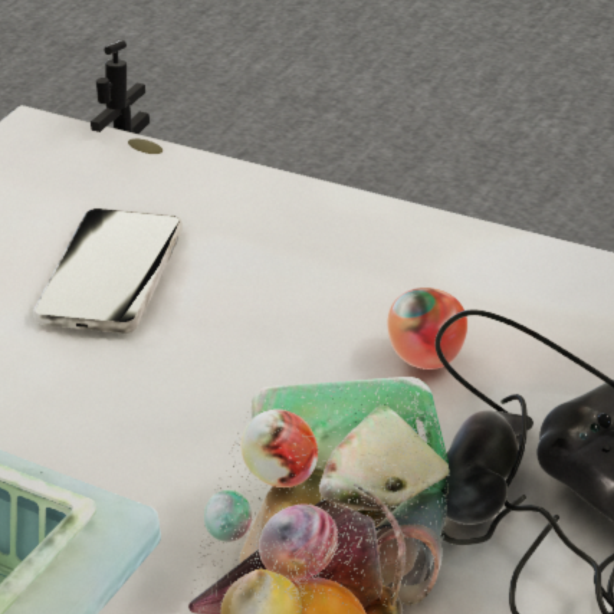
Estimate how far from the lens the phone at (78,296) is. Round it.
I'd estimate 1.4 m.
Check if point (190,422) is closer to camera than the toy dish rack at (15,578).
No.
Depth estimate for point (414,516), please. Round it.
Somewhere near 1.1 m.
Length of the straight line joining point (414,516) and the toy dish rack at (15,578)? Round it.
That's roughly 0.3 m.
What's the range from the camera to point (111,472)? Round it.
Depth: 1.2 m.
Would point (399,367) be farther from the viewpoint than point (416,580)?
Yes.
